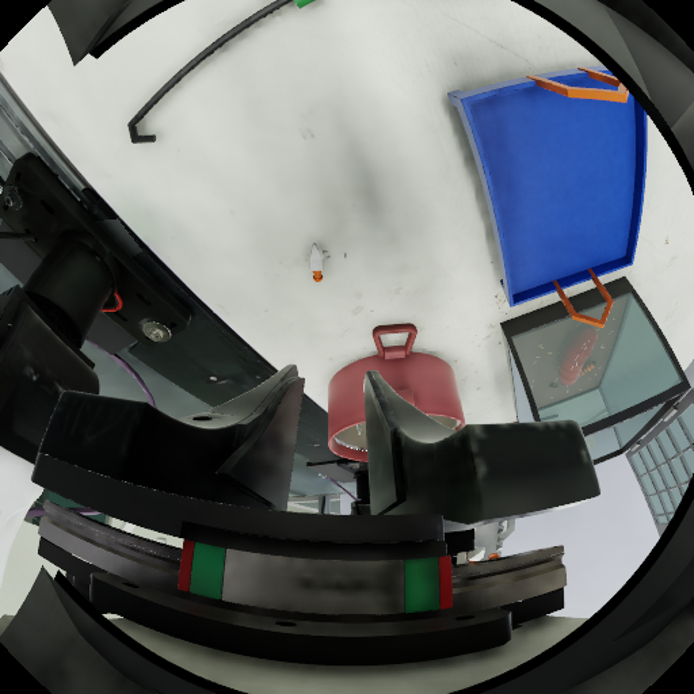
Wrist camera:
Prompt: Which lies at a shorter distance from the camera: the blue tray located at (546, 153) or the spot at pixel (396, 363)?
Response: blue tray located at (546, 153)

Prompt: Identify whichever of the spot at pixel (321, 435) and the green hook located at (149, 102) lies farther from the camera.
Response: spot at pixel (321, 435)

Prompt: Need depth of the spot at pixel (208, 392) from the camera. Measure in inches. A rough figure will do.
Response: 14

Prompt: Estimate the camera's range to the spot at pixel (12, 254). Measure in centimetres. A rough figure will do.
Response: 15

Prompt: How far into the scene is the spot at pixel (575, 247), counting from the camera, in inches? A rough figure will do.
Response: 7

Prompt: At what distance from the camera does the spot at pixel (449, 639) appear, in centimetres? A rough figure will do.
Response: 2

